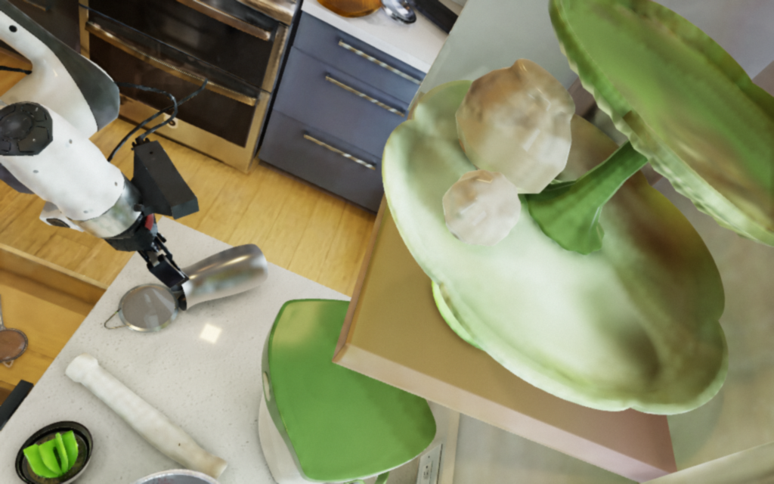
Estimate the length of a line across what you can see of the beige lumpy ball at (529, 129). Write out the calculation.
True size ≈ 8.6 cm
Opposite edges: (466, 93), (568, 152)
Size in the image = sqrt((568 - 466)^2 + (152 - 93)^2) = 118 px
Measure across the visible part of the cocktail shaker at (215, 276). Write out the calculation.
True size ≈ 17.2 cm
Opposite edges: (173, 291), (265, 260)
Size in the image = sqrt((265 - 173)^2 + (291 - 260)^2) = 97 px
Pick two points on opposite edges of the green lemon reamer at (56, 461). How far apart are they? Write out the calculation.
True size ≈ 5.1 cm
Opposite edges: (47, 441), (63, 474)
Size in the image = sqrt((63 - 47)^2 + (474 - 441)^2) = 37 px
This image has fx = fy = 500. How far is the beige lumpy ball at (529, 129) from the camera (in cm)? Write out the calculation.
Depth = focal length * true size / size in the image = 500 * 8.6 / 118 = 36.4 cm
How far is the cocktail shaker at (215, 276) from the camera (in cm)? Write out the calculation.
Depth = focal length * true size / size in the image = 500 * 17.2 / 97 = 88.7 cm
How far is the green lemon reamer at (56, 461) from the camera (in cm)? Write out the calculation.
Depth = focal length * true size / size in the image = 500 * 5.1 / 37 = 68.9 cm
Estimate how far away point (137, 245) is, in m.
0.717
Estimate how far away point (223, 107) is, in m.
2.064
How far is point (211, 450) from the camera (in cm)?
79.1
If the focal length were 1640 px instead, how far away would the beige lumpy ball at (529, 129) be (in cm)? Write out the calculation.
Depth = focal length * true size / size in the image = 1640 * 8.6 / 118 = 119.5 cm
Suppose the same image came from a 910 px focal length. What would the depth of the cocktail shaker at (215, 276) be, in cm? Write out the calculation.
Depth = focal length * true size / size in the image = 910 * 17.2 / 97 = 161.4 cm
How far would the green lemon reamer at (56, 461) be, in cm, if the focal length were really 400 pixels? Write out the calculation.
Depth = focal length * true size / size in the image = 400 * 5.1 / 37 = 55.1 cm
